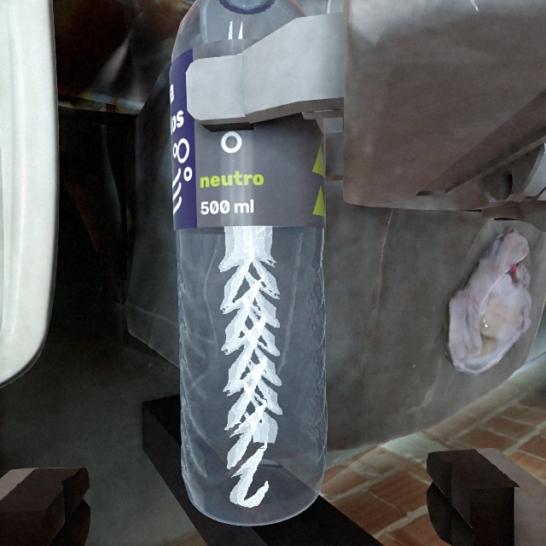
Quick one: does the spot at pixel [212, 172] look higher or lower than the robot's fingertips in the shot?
Higher
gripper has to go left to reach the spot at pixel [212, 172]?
Yes
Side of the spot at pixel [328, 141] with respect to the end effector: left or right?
right
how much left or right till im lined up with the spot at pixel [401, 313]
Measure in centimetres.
17.6 right
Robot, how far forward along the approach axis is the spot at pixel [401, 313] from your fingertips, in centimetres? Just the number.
35.9
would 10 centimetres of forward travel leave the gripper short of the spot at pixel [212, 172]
No
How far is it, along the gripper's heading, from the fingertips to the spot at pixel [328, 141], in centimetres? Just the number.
10.3
